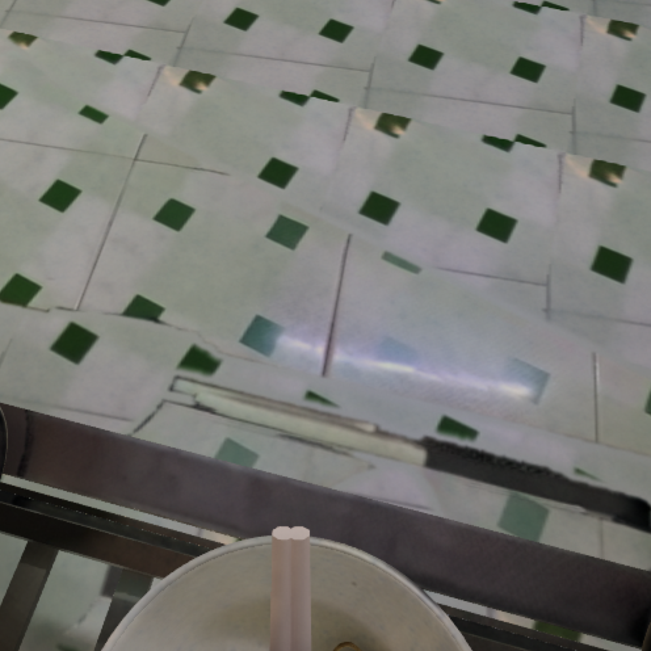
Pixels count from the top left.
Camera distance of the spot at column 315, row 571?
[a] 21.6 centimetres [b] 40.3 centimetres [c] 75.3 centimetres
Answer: [a]
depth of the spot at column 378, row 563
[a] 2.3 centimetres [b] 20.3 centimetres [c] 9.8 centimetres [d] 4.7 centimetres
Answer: [b]
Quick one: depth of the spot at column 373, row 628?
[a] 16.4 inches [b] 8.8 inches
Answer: [b]
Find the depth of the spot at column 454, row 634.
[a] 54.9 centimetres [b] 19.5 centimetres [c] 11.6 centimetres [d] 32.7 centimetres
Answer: [b]
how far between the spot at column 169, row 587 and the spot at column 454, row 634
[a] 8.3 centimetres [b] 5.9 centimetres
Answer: [a]
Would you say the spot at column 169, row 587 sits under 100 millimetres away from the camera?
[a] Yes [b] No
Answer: [b]
